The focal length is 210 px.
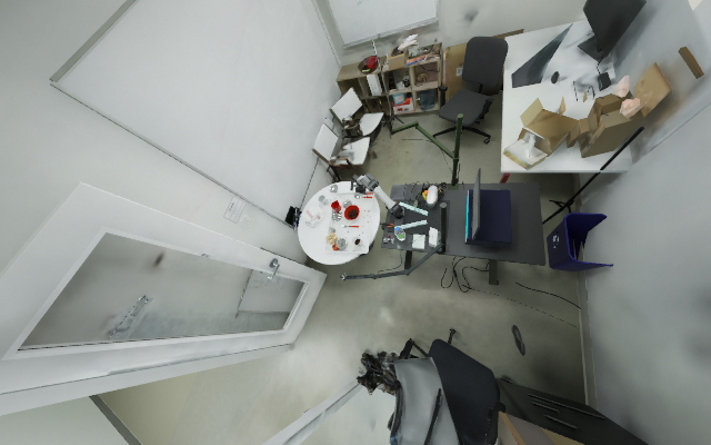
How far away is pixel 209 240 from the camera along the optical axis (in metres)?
1.371

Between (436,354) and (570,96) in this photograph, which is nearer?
(436,354)

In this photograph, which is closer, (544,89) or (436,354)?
(436,354)

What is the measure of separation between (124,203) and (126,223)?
0.323 ft

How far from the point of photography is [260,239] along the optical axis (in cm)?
213.6

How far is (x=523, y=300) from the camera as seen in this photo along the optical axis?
1950 millimetres

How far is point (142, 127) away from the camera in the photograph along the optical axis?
4.140ft

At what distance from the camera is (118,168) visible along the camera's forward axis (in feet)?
3.917

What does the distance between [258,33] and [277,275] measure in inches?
85.60

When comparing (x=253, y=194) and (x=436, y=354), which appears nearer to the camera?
(x=436, y=354)

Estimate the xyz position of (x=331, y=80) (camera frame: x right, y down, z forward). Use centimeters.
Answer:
(-33.4, -198.2, 295.5)

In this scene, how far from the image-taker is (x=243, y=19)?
1.748 meters

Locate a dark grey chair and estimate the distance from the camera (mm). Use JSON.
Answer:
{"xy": [478, 68], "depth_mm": 2291}

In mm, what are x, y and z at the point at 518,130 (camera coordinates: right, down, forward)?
(1422, -801, 1845)

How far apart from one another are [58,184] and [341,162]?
232.8 centimetres

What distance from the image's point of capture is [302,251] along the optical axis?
2.770m

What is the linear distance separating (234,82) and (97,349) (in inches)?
75.88

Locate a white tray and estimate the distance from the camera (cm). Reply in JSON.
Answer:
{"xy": [360, 219], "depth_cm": 205.5}

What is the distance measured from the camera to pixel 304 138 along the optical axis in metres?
2.574
